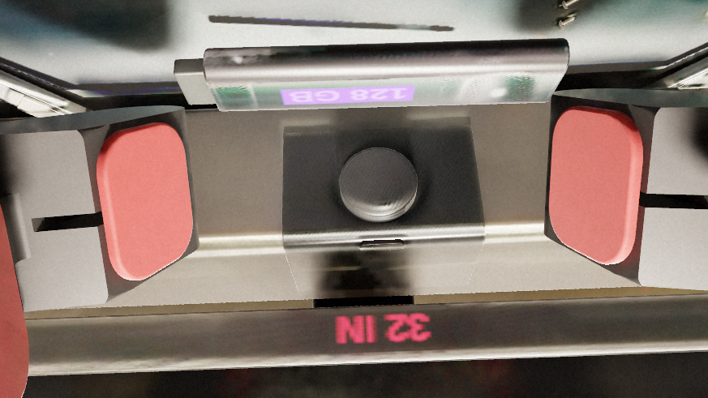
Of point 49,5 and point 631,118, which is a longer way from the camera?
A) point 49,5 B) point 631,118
A)
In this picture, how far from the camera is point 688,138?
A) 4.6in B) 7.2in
A)
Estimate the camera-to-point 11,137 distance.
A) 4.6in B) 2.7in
A)
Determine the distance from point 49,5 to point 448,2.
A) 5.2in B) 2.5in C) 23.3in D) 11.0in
A)
